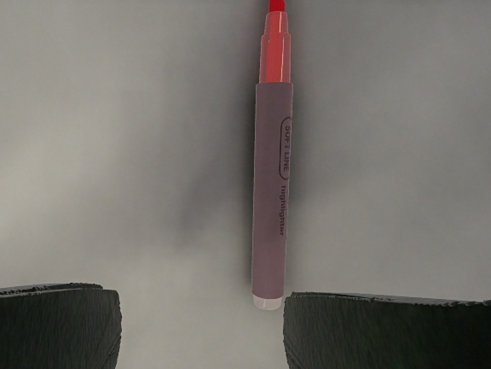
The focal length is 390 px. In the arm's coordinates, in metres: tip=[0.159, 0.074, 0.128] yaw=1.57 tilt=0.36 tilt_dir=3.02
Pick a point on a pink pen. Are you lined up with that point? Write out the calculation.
Pink pen: at (278, 89)
Where the gripper would land: (186, 227)
Offset right in the picture ≈ 0.028 m
Offset up in the picture ≈ 0.047 m
Picture right, in the arm's axes = (cos(yaw), sin(yaw)) = (cos(1.57), sin(1.57)) = (0.001, 1.000)
Picture up, in the arm's axes = (-sin(yaw), cos(yaw)) = (-1.000, 0.001)
Move = offset right · picture right + offset up · picture up = 0.028 · (0.001, 1.000) + 0.047 · (-1.000, 0.001) = (-0.047, 0.028) m
Target = tip + move = (0.159, 0.074) + (-0.047, 0.028) = (0.112, 0.102) m
Distance to move = √((-0.047)² + 0.028²) = 0.055 m
Lined up (within 0.02 m)? 0.055 ≥ 0.02, so no
